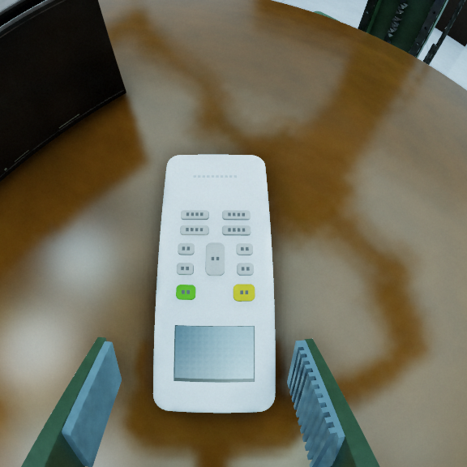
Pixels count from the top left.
To center on the spot at pixel [128, 175], the arm must translate left.
Aligning the TCP with the spot at pixel [83, 156] requires a shift to the left.
Lining up the fingers on the white remote control @ [200, 271] means moving them 0.1 in to the left and 1.0 in up.
The straight-line distance between the gripper tips and the spot at pixel [398, 236] is 5.4 in.
In my own camera frame, to point at the spot at pixel [128, 175] I have to go up.
